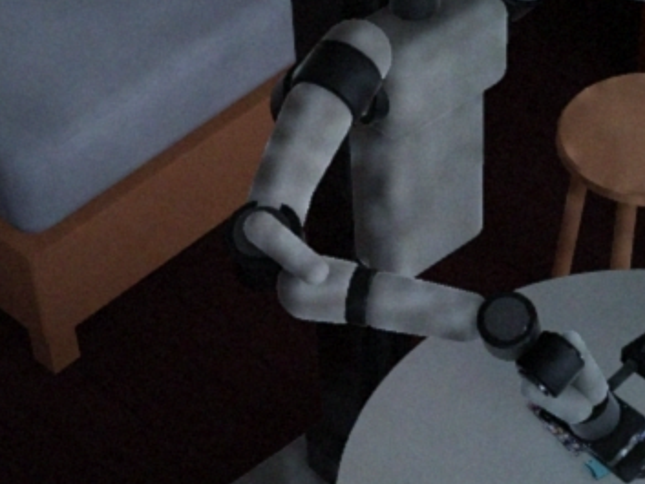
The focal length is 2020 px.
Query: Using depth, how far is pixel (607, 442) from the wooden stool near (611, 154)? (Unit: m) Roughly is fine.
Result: 1.2 m
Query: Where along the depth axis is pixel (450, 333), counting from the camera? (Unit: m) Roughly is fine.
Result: 2.1 m
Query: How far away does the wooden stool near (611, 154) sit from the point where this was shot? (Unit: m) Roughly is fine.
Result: 3.4 m
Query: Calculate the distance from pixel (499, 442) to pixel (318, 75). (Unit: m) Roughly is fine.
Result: 0.6 m
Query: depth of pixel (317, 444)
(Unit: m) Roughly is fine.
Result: 3.2 m
